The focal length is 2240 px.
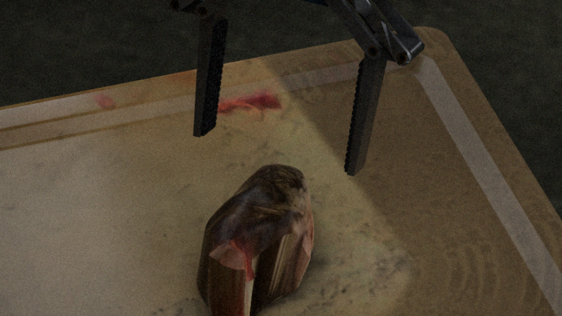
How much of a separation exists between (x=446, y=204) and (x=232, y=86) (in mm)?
187

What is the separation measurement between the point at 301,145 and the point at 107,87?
0.487 feet

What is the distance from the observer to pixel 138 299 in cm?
145.1

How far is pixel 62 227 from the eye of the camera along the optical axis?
1501 millimetres

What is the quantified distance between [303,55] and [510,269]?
253 mm

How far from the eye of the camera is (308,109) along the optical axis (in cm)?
159.8

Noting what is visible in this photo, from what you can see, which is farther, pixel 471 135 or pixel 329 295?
pixel 471 135

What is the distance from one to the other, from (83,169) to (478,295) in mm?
291

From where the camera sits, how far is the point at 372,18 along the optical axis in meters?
1.335

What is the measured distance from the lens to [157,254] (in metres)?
1.483

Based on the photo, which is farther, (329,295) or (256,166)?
(256,166)

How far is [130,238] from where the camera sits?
149.4 cm

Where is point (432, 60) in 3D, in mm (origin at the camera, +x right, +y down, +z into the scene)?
(110, -71, 1630)

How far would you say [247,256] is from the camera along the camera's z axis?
140.9 centimetres

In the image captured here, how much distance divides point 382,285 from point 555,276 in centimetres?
11.3

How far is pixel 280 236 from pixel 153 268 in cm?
10.2

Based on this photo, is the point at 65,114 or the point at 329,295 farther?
the point at 65,114

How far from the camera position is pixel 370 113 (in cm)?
136.8

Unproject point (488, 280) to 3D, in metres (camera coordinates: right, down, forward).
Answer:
(0.136, 0.080, 1.469)

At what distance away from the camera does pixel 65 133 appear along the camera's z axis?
1571 mm

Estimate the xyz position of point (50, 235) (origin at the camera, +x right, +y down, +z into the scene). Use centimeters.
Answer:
(-15.4, 5.2, 149.5)
